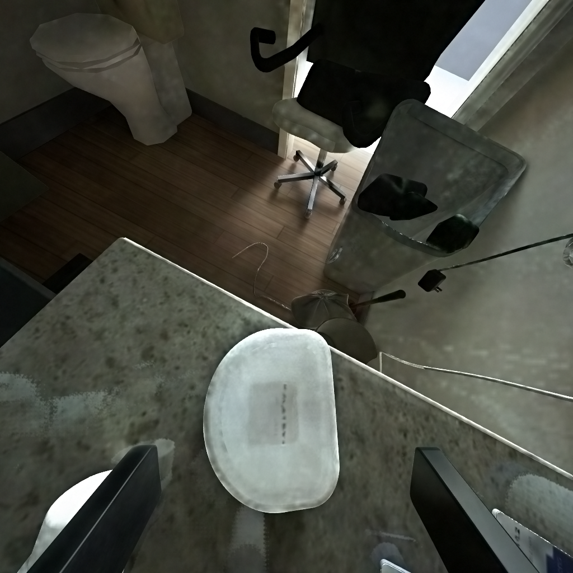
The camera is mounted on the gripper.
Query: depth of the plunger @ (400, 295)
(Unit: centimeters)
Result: I'd say 63.5cm.
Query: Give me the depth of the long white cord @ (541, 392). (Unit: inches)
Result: The long white cord @ (541, 392) sits about 9.2in away.
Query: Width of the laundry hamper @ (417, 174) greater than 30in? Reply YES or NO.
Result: NO.
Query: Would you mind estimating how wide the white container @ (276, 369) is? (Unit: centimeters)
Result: Best guess: 6.3cm.
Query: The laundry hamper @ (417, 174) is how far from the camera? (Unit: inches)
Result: It's about 27.1in away.
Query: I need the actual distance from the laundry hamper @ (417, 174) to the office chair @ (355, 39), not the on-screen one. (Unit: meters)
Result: Looks like 0.752m.
